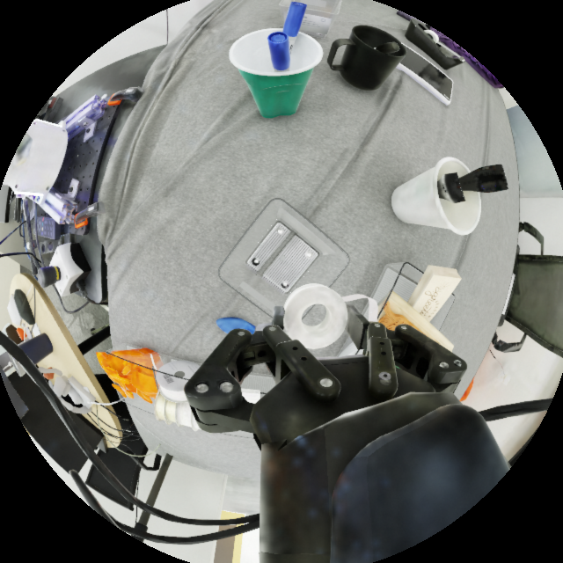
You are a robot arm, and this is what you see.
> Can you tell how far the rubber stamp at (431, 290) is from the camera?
The camera is 20.9 centimeters from the rubber stamp at (431, 290).
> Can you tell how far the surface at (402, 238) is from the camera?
The camera is 27.4 centimeters from the surface at (402, 238).
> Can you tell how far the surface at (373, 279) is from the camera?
The camera is 28.6 centimeters from the surface at (373, 279).
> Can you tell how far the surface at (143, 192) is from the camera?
The camera is 25.1 centimeters from the surface at (143, 192).
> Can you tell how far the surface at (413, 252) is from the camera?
The camera is 27.7 centimeters from the surface at (413, 252).
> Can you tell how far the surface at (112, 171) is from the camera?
The camera is 21.4 centimeters from the surface at (112, 171).
